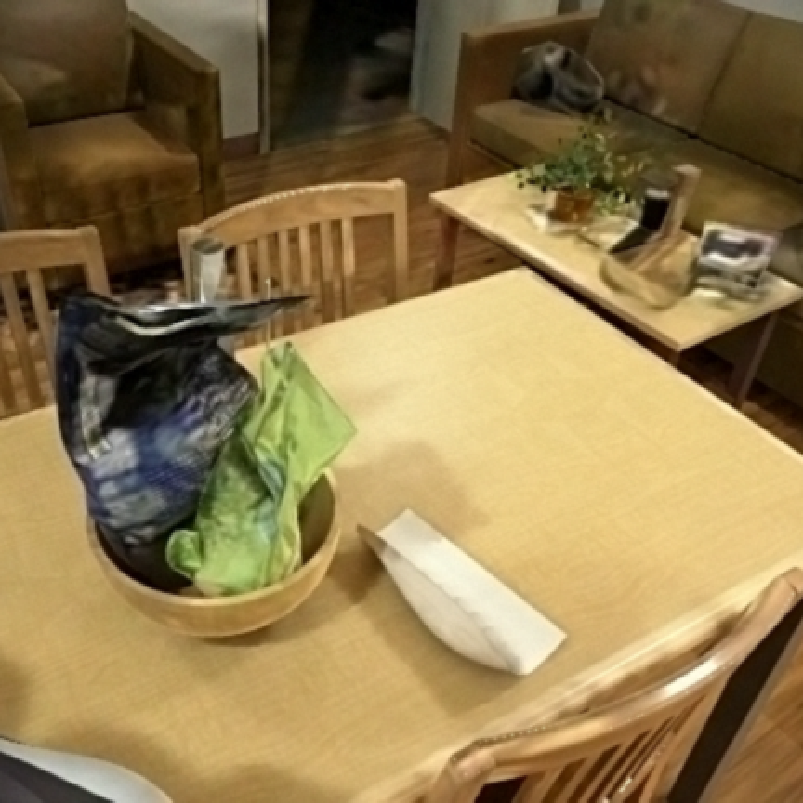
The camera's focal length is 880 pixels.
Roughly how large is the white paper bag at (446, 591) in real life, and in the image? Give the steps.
Actual span ≈ 24.1 cm
Endpoints: (366, 528), (538, 665)
Apparent span = √((538 − 366)² + (665 − 528)²) = 220 px
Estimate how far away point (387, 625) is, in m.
1.002
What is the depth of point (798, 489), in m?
1.195
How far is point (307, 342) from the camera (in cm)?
143.9
